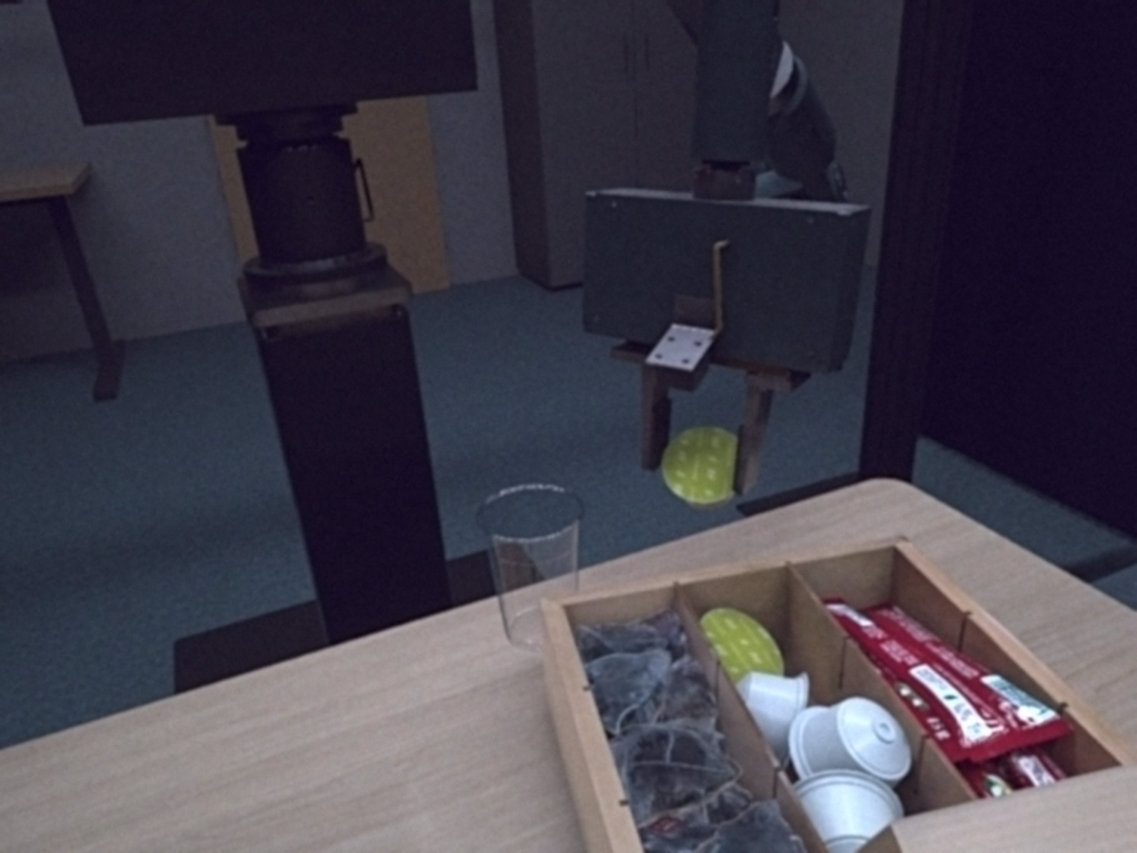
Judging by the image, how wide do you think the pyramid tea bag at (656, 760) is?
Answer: approximately 0.045m
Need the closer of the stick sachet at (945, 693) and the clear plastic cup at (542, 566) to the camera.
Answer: the stick sachet
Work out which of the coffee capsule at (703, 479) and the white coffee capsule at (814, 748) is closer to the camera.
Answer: the white coffee capsule
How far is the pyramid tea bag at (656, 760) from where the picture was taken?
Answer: approximately 0.371m
